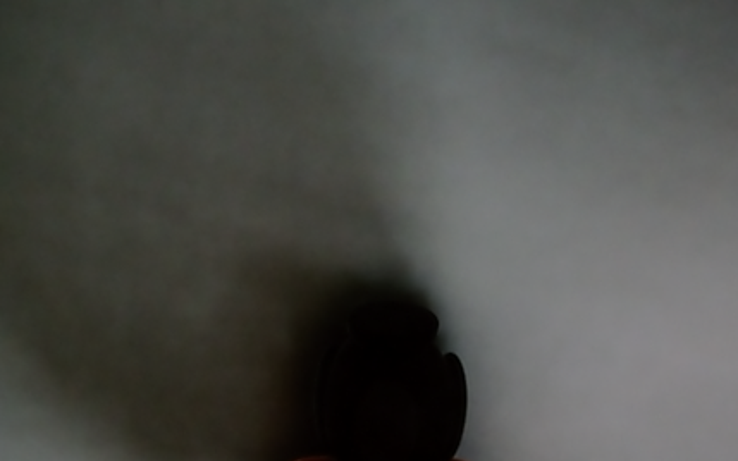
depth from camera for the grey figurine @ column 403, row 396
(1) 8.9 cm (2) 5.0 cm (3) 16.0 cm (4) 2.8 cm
(3)
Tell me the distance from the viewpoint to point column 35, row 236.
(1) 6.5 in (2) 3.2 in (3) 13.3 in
(1)
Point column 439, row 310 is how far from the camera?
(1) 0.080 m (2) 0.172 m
(2)
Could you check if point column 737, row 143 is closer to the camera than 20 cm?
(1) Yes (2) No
(1)
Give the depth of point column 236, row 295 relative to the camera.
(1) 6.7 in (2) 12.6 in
(1)
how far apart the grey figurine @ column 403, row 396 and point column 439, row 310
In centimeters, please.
1.7 cm
